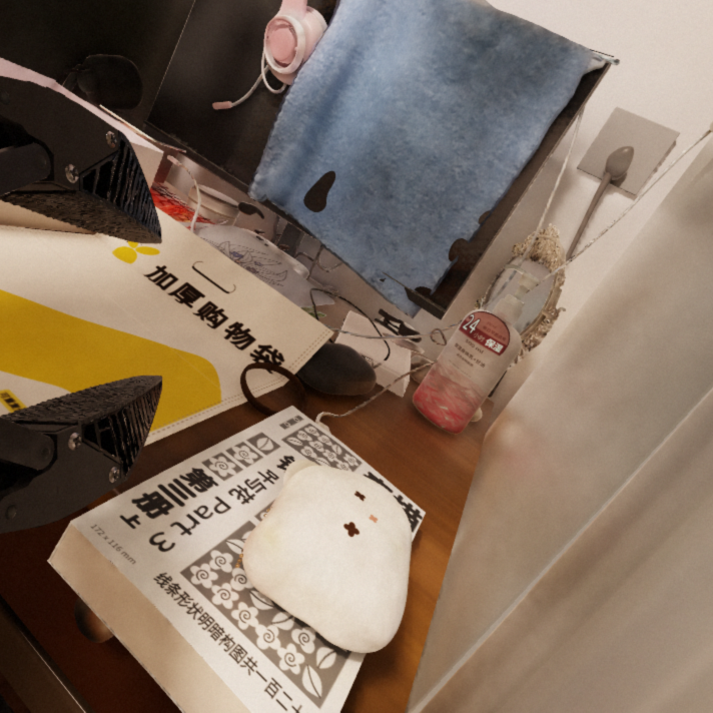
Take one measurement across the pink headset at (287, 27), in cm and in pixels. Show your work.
Physical size ≈ 6.2 cm
Opposite edges: (272, 19), (314, 43)
Size in pixels = √((314 - 272)² + (43 - 19)²) = 48 px
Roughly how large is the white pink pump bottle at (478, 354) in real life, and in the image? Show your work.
Physical size ≈ 14.1 cm
Opposite edges: (432, 423), (505, 314)
Size in pixels = √((505 - 432)² + (423 - 314)²) = 131 px
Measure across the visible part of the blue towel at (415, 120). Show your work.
Physical size ≈ 30.4 cm
Opposite edges: (314, 44), (508, 189)
Size in pixels = √((508 - 314)² + (189 - 44)²) = 242 px
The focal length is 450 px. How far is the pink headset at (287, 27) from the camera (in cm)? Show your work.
Depth = focal length × physical size / size in pixels = 450 × 6.2 / 48 = 58.1 cm
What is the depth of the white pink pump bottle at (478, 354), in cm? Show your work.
Depth = focal length × physical size / size in pixels = 450 × 14.1 / 131 = 48.4 cm
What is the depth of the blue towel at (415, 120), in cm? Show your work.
Depth = focal length × physical size / size in pixels = 450 × 30.4 / 242 = 56.5 cm
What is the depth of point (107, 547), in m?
0.17
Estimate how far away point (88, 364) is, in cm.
29.5
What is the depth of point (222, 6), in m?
0.67
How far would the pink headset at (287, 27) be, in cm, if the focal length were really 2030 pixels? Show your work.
Depth = focal length × physical size / size in pixels = 2030 × 6.2 / 48 = 262.2 cm
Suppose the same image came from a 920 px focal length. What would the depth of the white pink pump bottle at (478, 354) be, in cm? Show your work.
Depth = focal length × physical size / size in pixels = 920 × 14.1 / 131 = 99.0 cm
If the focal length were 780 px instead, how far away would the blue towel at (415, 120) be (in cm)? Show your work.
Depth = focal length × physical size / size in pixels = 780 × 30.4 / 242 = 98.0 cm
